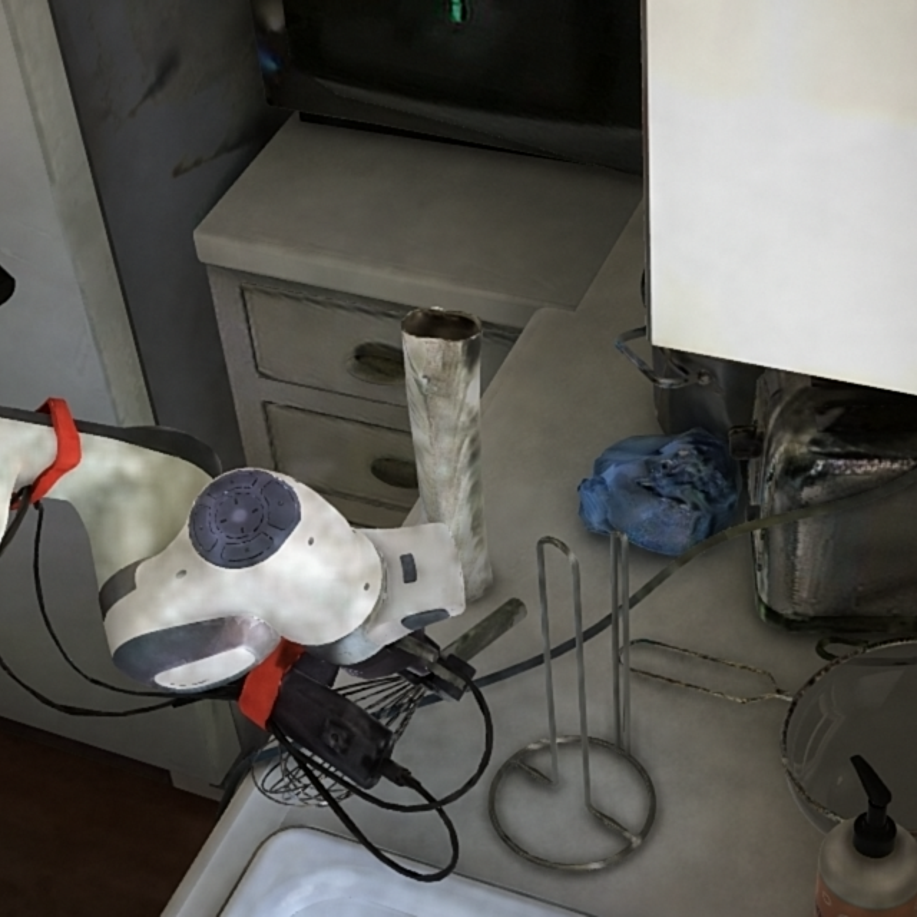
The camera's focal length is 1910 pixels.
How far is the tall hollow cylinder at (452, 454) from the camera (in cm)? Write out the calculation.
Actual span ≈ 5.2 cm
Edge pixels: (415, 456), (481, 453)
Span in the image = √((481 - 415)² + (456 - 453)²) = 66 px
Depth = focal length · actual span / span in the image = 1910 · 5.2 / 66 = 150.5 cm
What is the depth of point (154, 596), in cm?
122.5
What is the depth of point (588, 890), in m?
1.390
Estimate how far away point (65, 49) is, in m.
1.897
